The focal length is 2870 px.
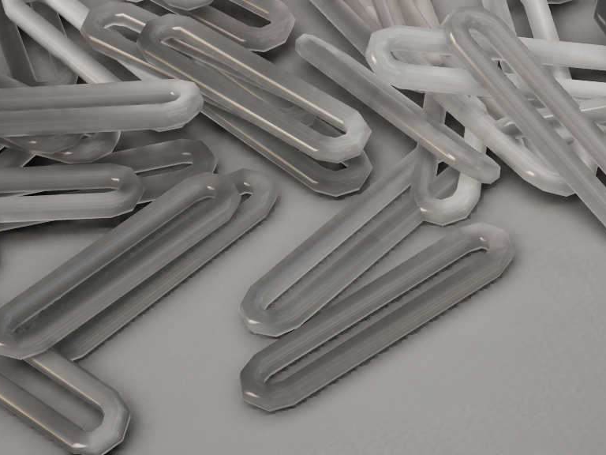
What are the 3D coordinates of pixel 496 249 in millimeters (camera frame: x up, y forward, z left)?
(-4, 538, -36)

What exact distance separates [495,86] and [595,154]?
0.02 m

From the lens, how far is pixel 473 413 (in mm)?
516

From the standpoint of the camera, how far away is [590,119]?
0.54m

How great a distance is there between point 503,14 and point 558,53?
0.02 meters

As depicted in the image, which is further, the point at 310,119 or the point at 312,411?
the point at 310,119

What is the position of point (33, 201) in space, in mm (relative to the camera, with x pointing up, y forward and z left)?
(5, 562, 53)

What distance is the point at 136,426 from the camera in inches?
20.92

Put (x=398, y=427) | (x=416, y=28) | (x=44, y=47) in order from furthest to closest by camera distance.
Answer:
(x=44, y=47)
(x=416, y=28)
(x=398, y=427)

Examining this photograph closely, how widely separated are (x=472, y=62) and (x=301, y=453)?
0.08 meters

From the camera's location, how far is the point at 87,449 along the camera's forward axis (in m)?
0.52

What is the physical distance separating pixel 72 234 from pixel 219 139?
3.6 cm

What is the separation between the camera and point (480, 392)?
0.52 m

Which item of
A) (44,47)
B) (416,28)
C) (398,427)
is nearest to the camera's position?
(398,427)

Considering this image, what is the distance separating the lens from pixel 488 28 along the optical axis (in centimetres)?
54.8

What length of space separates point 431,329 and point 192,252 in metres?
0.05

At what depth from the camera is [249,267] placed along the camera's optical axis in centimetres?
55.4

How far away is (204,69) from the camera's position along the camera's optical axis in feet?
1.88

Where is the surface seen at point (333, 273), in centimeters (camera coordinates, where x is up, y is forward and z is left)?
(-0.9, 54.3, -0.6)

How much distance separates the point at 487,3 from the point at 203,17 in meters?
0.06

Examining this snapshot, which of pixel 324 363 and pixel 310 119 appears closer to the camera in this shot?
pixel 324 363

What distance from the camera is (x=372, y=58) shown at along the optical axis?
545 mm

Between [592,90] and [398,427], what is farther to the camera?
[592,90]
